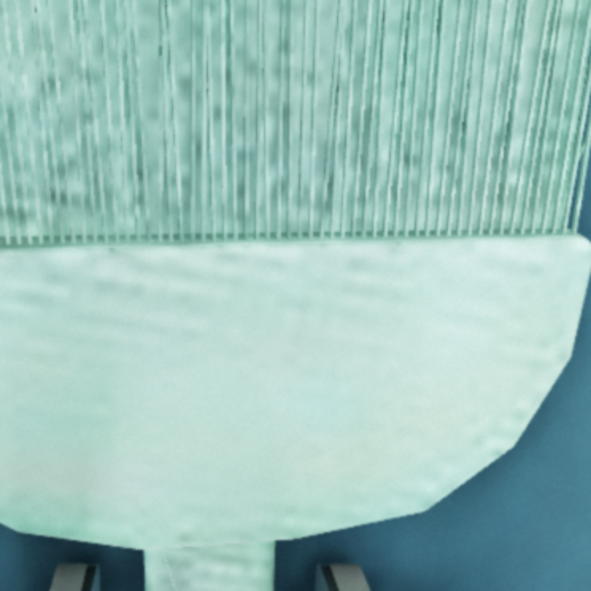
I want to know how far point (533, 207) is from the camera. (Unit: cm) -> 13.4 cm
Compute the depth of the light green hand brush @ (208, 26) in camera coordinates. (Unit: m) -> 0.116 m
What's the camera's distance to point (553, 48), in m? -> 0.126 m
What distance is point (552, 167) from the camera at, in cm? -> 13.2 cm
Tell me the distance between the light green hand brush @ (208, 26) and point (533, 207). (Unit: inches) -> 2.2 in
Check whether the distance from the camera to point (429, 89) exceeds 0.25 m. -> no
